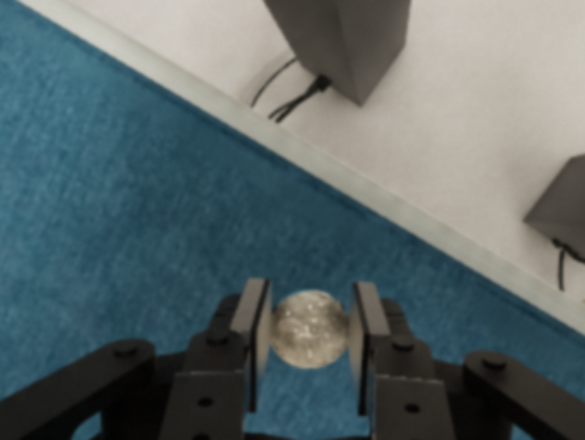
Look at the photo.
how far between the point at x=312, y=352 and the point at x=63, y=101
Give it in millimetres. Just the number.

165

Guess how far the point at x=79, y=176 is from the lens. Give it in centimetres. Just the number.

24

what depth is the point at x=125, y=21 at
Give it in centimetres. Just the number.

103

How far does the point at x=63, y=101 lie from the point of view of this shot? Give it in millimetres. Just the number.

236

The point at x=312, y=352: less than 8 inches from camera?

Yes

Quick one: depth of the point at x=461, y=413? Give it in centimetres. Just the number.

10

